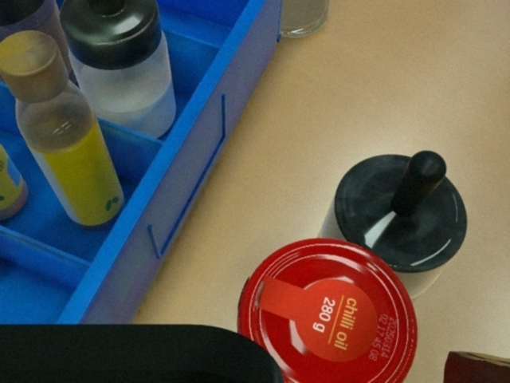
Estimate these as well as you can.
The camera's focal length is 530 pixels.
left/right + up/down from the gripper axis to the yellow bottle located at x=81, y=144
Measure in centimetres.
You'd move 9.7 centimetres left and 1.0 centimetres down.

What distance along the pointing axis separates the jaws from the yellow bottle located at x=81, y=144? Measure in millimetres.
Close to 144 millimetres.

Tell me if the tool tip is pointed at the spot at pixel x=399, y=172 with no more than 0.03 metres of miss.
No.

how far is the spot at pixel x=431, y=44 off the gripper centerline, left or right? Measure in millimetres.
My estimate is 143 millimetres right.

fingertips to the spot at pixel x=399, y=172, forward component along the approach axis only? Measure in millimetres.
Approximately 124 millimetres.

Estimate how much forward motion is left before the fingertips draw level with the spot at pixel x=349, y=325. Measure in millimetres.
I'd say 42 millimetres.

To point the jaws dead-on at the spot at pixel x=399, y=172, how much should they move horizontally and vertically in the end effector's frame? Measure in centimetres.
Move 6.0 centimetres right and 1.6 centimetres down.

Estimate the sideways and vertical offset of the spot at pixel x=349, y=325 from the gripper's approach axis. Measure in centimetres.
You'd move 2.5 centimetres right and 3.4 centimetres down.

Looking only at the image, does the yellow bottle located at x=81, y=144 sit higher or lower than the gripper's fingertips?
In the image, the yellow bottle located at x=81, y=144 appears higher than the gripper's fingertips.

